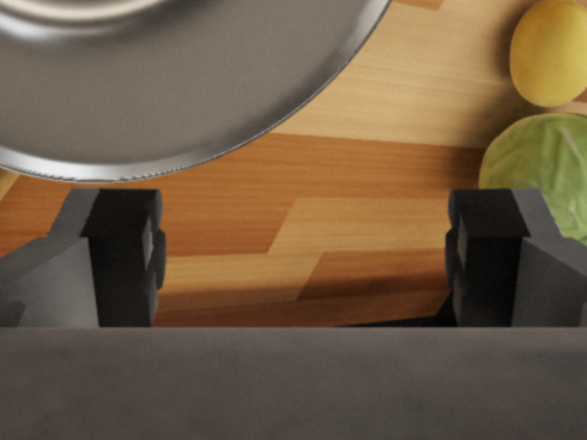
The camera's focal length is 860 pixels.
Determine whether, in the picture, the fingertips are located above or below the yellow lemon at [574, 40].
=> below
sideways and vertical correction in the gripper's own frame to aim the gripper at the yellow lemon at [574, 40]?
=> right: 9.9cm and down: 3.0cm
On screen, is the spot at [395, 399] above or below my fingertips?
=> below
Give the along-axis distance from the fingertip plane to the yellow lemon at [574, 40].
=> 17.0cm
